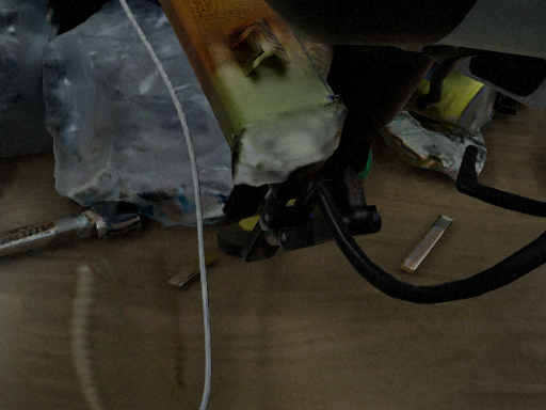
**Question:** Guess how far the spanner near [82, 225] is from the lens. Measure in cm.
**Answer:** 46.8

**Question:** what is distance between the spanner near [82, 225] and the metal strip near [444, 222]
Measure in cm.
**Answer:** 24.5

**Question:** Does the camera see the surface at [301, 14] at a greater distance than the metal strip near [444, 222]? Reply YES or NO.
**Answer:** NO

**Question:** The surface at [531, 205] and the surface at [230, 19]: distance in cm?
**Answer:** 12.7

